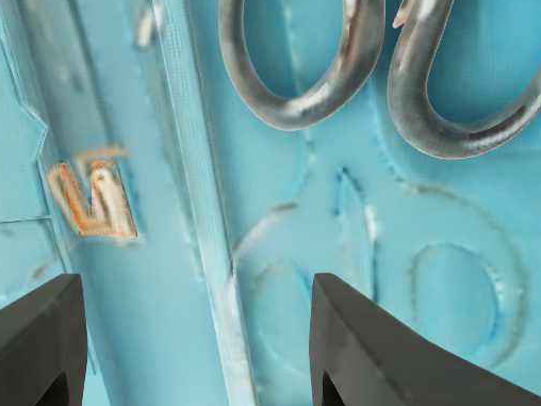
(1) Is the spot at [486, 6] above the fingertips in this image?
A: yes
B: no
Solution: A: yes
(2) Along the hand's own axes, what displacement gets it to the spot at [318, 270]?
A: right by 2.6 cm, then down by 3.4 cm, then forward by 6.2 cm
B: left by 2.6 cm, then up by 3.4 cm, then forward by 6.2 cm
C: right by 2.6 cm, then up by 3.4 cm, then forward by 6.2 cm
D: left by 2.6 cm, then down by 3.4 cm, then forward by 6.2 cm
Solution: A: right by 2.6 cm, then down by 3.4 cm, then forward by 6.2 cm
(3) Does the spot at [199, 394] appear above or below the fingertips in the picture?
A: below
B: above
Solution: A: below
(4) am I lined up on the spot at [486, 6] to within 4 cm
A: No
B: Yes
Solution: A: No
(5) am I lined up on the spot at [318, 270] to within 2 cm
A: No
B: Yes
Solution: A: No
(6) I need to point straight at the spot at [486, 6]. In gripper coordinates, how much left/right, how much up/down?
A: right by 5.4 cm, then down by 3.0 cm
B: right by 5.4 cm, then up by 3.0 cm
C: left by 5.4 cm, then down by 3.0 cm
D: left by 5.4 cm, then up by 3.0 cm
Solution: B: right by 5.4 cm, then up by 3.0 cm
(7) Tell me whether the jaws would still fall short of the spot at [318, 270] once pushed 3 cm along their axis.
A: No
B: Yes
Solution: B: Yes
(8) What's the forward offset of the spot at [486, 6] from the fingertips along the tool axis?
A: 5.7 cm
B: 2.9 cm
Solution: A: 5.7 cm
